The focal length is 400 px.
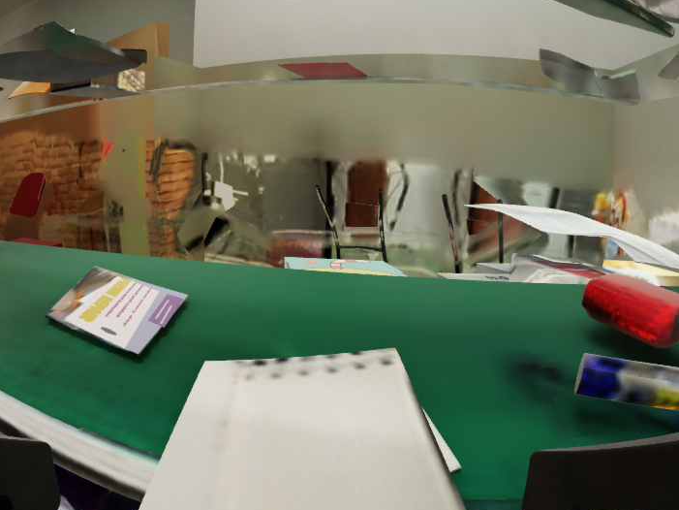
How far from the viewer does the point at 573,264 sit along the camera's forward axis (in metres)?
0.336

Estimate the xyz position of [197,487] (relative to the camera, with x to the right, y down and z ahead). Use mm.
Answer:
(-26, 45, 64)

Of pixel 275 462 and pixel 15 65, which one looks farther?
pixel 15 65

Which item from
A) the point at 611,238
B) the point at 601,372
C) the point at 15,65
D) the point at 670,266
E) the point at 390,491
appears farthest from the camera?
the point at 15,65

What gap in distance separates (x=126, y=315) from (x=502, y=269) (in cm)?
46.5

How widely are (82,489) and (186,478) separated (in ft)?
0.338

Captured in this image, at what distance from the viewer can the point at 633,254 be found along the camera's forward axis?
0.218m

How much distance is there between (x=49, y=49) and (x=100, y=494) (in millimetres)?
363

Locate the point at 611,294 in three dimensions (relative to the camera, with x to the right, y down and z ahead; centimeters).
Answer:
(11.3, 1.8, 13.8)

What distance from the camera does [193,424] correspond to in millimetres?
83

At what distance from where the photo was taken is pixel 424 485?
6.8cm

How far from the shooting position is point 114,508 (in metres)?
0.119

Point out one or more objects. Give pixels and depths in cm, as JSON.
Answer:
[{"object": "red box", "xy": [615, 295], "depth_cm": 13.6}, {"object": "dark gray folded cloth", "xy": [54, 67], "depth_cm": 31.3}]

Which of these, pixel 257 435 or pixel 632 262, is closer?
pixel 257 435

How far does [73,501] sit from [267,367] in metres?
0.104

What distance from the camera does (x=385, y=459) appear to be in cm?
7.6

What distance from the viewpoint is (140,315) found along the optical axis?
161 mm

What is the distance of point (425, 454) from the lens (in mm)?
78
